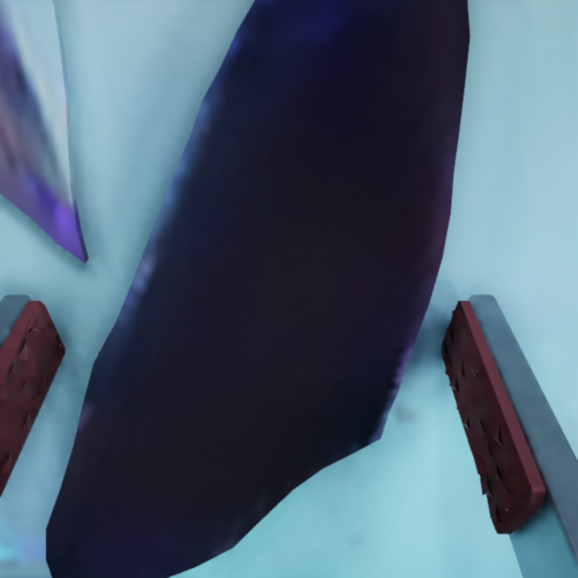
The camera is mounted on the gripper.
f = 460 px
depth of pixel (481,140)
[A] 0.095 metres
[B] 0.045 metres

A

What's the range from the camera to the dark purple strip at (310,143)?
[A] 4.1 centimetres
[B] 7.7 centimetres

B

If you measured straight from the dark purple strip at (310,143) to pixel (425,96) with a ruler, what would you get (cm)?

1.9 centimetres

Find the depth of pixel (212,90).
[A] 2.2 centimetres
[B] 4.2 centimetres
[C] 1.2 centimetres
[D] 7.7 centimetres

D

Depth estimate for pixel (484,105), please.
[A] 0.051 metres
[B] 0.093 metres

B

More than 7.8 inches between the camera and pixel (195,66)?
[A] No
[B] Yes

A

